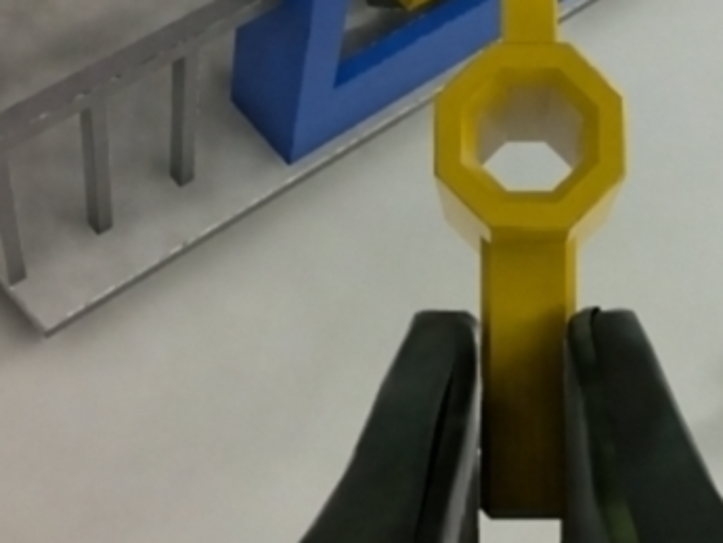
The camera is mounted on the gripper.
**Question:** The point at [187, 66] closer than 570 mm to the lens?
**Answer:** yes

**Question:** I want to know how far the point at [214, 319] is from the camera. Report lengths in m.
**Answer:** The camera is 0.317 m from the point at [214, 319].

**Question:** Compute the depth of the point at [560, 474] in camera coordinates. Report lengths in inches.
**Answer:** It's 5.1 in away.

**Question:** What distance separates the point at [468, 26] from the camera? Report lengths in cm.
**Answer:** That's 33.4 cm.

